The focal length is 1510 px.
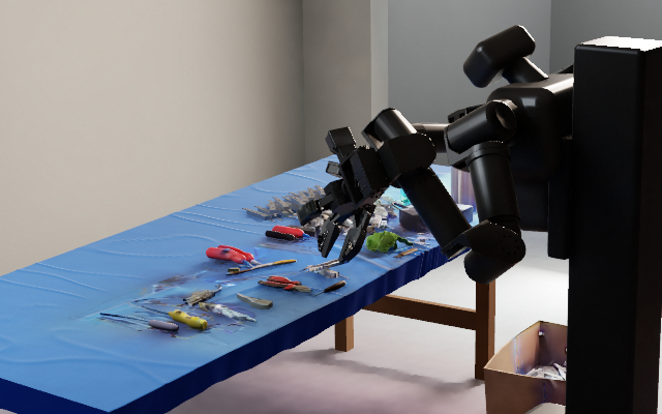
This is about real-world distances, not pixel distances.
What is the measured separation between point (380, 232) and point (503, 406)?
72.3 centimetres

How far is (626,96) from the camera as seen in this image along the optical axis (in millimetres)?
3110

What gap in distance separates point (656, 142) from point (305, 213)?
75.7 centimetres

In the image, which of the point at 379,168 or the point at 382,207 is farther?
the point at 382,207

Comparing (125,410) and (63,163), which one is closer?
(125,410)

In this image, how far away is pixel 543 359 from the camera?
14.868 feet

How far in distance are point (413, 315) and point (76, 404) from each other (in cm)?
203.3

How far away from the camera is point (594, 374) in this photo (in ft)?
10.828

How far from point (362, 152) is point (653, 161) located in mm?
647

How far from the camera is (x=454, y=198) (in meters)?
4.102

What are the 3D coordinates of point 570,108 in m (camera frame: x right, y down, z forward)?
(0.514, -0.212, 3.234)

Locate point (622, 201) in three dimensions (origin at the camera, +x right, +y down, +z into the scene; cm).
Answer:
(61.2, -1.2, 316.8)

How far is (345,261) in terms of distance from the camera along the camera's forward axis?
3.617 metres

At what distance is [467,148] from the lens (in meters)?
3.153

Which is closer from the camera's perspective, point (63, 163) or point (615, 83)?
point (615, 83)

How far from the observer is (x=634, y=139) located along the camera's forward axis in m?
3.120

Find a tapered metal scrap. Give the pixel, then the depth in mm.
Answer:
(258, 303), 3346 mm

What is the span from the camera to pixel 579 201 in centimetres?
323.0
